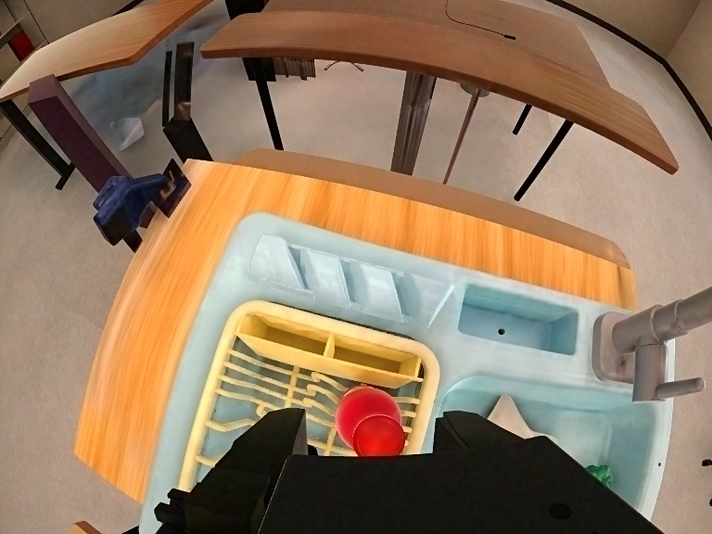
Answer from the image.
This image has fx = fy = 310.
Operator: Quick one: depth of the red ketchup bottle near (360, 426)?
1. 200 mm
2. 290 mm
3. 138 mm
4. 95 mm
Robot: 4
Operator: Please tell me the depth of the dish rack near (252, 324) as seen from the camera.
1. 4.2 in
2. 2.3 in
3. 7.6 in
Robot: 3
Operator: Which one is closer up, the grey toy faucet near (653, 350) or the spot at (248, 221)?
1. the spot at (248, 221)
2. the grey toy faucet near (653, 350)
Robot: 2
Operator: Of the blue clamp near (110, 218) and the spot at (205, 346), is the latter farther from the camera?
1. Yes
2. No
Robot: 2
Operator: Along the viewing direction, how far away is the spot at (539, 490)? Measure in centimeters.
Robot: 1.7 cm.
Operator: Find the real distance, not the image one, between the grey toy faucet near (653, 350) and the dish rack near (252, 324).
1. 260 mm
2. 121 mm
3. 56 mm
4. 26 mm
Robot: 1
